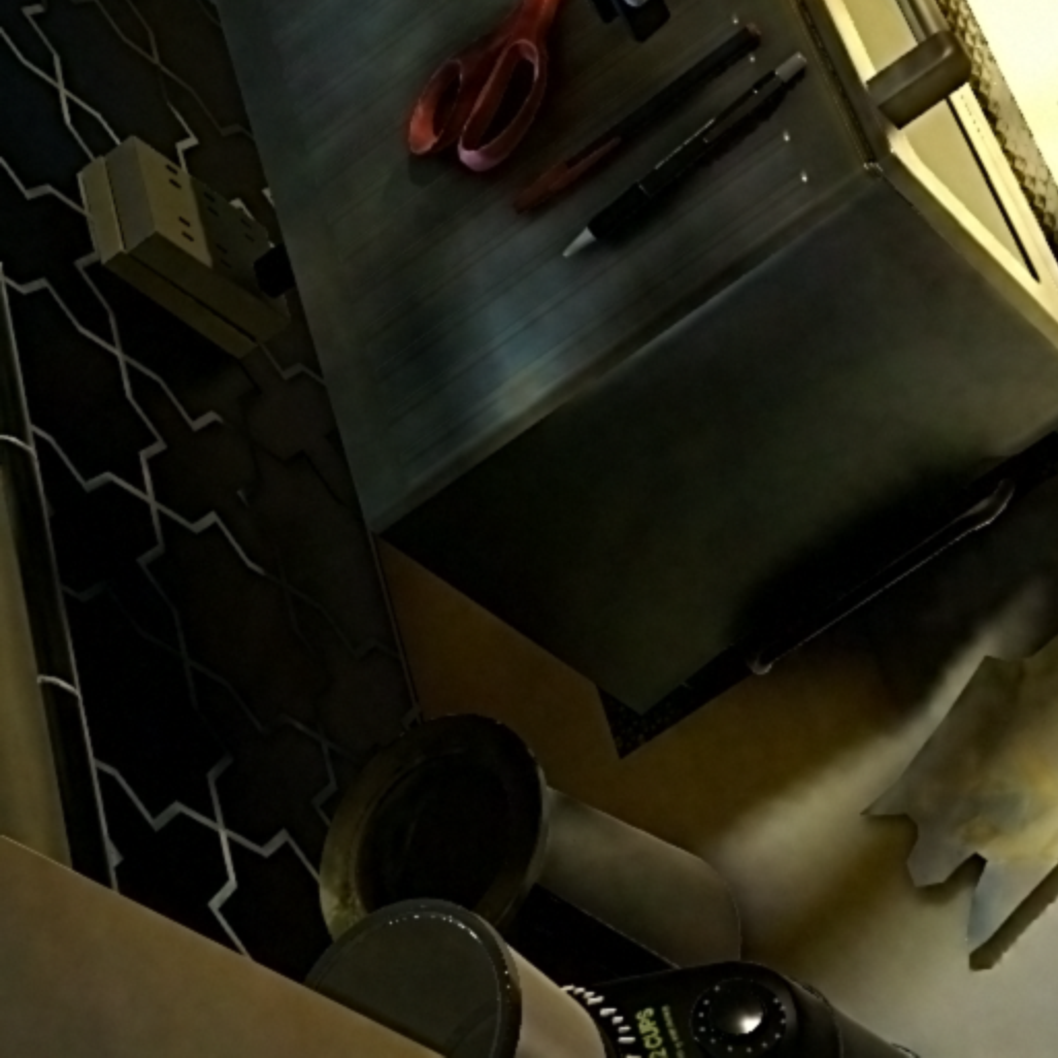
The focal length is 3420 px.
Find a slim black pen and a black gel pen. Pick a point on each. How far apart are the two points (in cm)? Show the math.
Slim black pen: at (679, 83), depth ≈ 161.6 cm
Black gel pen: at (603, 227), depth ≈ 160.2 cm
Offset across the image ≈ 7.8 cm
Depth offset = 161.6 - 160.2 = 1.4 cm
Straight-line distance = √(offset across the image² + depth offset²) = √(7.8² + 1.4²) = 7.9 cm
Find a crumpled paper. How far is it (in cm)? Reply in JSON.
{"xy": [1015, 801], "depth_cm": 164.5}
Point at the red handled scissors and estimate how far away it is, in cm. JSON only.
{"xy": [483, 54], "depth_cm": 169.0}
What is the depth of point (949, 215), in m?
1.57
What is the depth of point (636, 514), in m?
1.66
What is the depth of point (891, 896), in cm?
167.2
